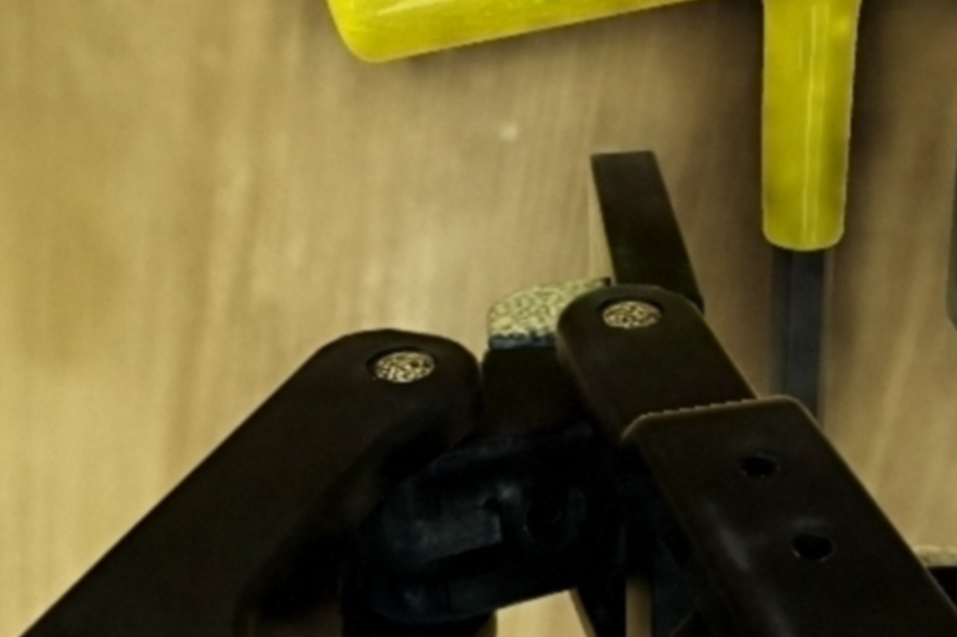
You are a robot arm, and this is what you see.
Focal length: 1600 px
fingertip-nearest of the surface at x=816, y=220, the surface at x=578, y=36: The surface at x=816, y=220.
